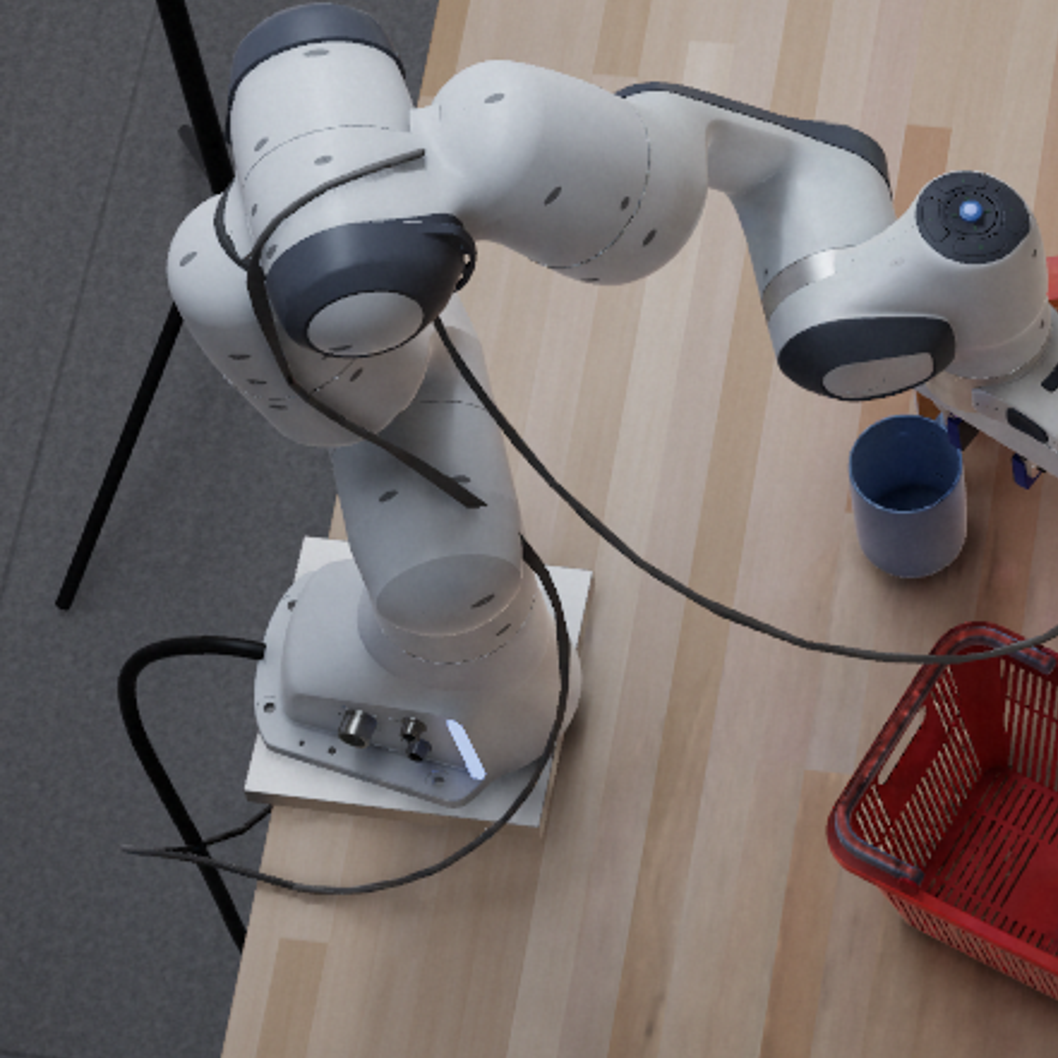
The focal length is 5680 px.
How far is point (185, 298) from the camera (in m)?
3.36
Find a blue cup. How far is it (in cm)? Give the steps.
Pixel: (908, 536)
Edges: (904, 415), (912, 577)
Size in the image = √((912 - 904)² + (577 - 415)²) = 162 px
True size ≈ 11.6 cm
Depth = focal length · true size / size in the image = 5680 · 11.6 / 162 = 406.7 cm
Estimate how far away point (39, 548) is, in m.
4.90
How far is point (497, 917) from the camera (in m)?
3.84
